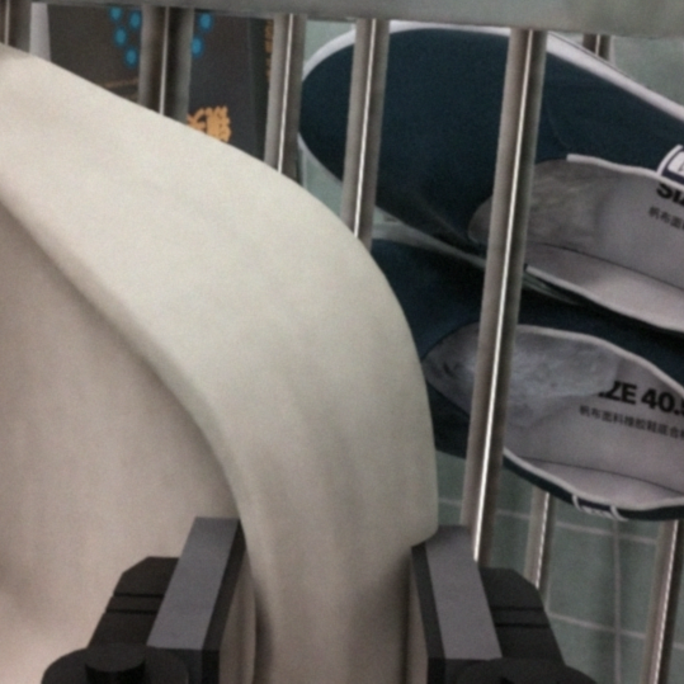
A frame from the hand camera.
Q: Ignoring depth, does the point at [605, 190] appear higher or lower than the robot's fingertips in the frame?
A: higher
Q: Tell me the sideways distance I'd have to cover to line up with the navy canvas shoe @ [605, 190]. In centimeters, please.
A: right: 9.9 centimeters
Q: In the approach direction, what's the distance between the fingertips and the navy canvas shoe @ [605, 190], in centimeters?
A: ~38.2 centimeters
